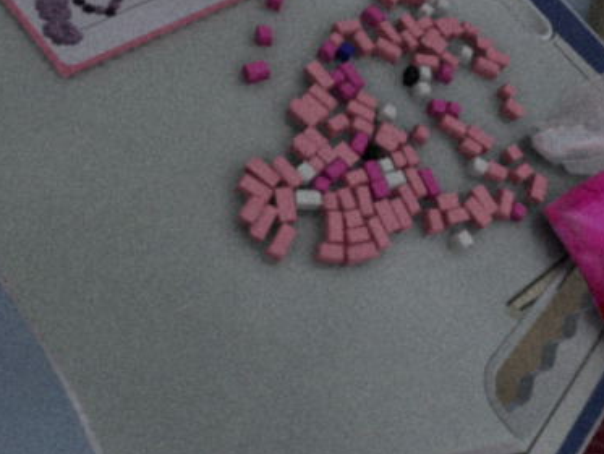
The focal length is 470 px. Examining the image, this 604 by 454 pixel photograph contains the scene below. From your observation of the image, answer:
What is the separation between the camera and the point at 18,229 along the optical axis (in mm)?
195

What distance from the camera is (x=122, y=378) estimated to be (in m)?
0.19

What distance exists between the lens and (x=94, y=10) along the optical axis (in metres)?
0.23

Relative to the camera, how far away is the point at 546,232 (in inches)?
10.27

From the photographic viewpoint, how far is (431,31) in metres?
0.27

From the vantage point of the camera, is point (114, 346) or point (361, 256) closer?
point (114, 346)

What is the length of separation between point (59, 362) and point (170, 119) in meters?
0.11

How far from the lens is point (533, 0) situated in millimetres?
321

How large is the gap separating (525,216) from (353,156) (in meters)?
0.11

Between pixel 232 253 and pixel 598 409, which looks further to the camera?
pixel 598 409

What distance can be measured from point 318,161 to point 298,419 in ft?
0.38

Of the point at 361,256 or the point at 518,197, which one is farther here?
the point at 518,197

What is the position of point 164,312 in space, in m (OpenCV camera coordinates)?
(-0.057, 0.035, 0.199)

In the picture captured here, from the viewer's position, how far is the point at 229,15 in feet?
0.82

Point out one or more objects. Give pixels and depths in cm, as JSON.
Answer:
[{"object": "pink bag", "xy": [601, 244], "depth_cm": 24.0}]

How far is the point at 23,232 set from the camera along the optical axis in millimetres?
195

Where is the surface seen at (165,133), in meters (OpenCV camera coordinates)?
(-0.064, -0.045, 0.223)

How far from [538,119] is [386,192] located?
0.430ft
